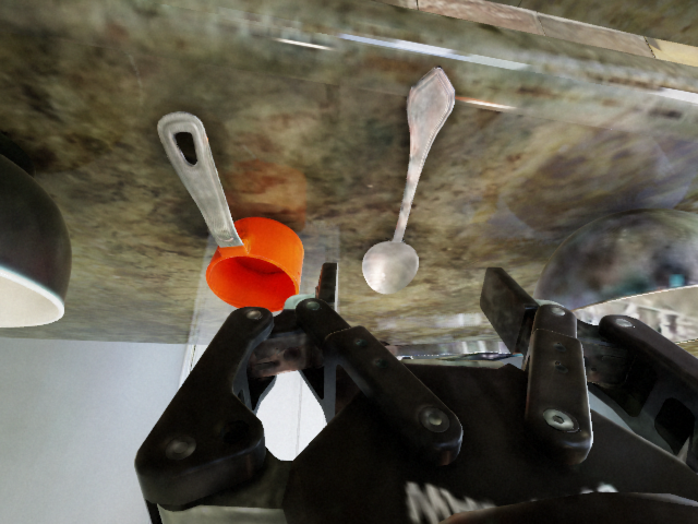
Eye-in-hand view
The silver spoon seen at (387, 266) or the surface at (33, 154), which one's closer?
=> The surface at (33, 154)
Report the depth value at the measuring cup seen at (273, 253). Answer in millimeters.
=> About 189 mm
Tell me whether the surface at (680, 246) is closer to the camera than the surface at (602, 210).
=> Yes
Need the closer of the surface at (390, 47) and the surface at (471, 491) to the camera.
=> The surface at (471, 491)
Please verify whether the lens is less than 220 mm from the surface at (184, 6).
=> Yes
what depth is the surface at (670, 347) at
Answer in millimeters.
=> About 102 mm
